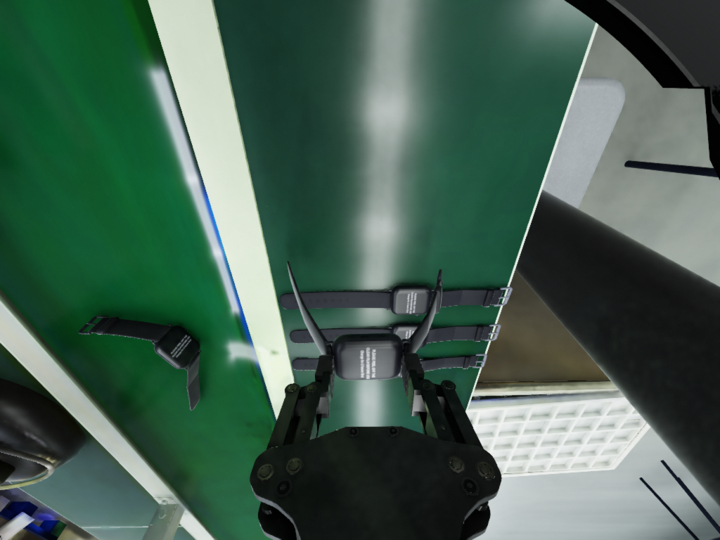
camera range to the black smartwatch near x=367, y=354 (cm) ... 16.5
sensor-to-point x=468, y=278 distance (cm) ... 29.3
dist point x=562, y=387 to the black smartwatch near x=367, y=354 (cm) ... 64.1
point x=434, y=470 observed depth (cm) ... 10.2
